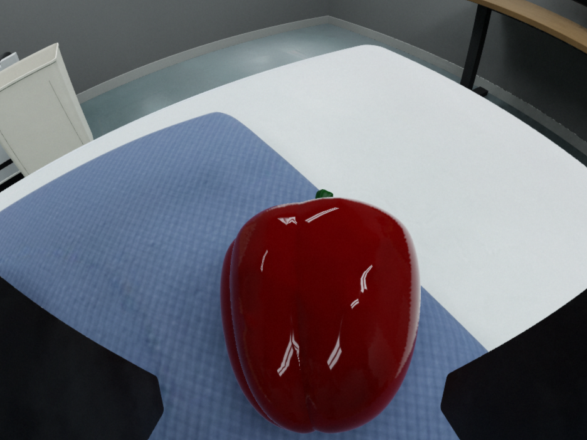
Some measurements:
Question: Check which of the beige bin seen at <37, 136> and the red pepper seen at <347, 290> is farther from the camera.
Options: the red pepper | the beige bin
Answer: the beige bin

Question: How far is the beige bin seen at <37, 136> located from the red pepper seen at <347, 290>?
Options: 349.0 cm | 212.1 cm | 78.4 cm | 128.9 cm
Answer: 128.9 cm

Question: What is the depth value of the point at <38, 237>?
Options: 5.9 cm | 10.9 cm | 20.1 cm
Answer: 20.1 cm

